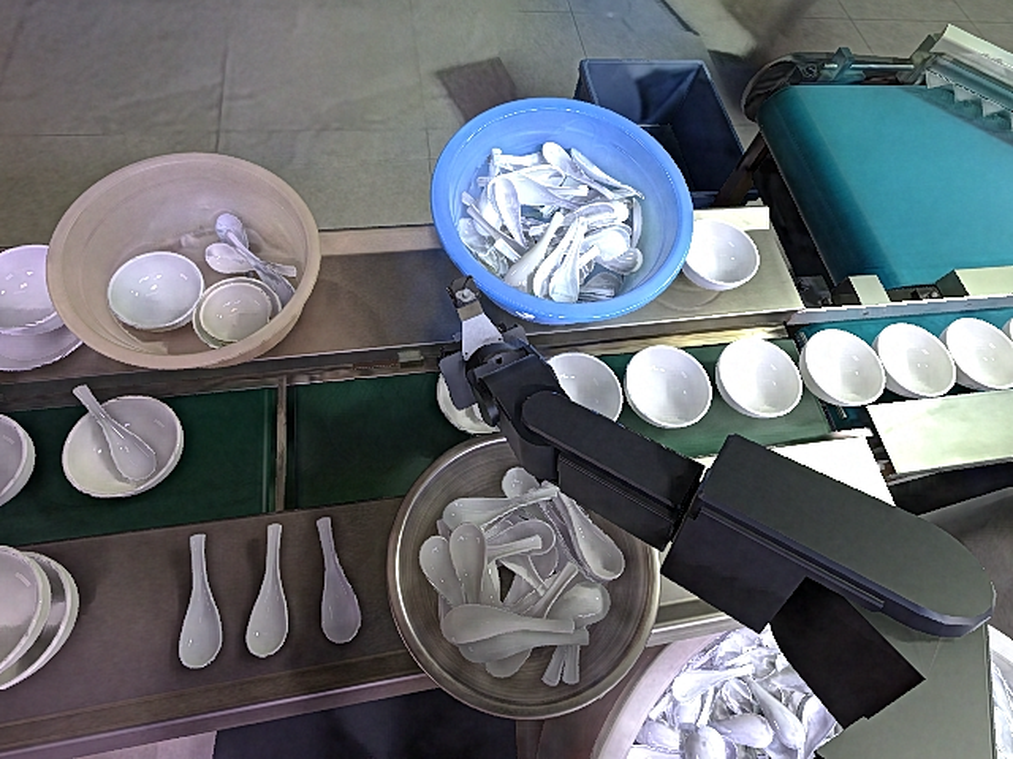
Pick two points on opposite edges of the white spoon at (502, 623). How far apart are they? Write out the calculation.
Real size ≈ 12.4 cm
Edges: (442, 623), (574, 623)
Size in pixels = 574 - 442 = 132 px
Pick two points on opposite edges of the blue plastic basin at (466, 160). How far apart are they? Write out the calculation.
Real size ≈ 33.0 cm
Edges: (430, 211), (692, 211)
Size in pixels = 692 - 430 = 262 px
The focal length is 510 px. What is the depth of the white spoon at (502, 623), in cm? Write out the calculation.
Depth = focal length · real size / size in pixels = 510 · 12.4 / 132 = 47.9 cm
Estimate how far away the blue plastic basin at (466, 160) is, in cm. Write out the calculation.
Depth = focal length · real size / size in pixels = 510 · 33.0 / 262 = 64.2 cm
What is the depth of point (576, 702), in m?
0.424
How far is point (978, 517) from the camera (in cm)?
113.7
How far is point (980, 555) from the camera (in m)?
1.056
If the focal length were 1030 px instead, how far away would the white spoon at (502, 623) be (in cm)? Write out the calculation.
Depth = focal length · real size / size in pixels = 1030 · 12.4 / 132 = 96.8 cm
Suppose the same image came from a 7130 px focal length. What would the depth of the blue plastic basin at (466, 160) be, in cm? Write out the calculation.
Depth = focal length · real size / size in pixels = 7130 · 33.0 / 262 = 898.1 cm
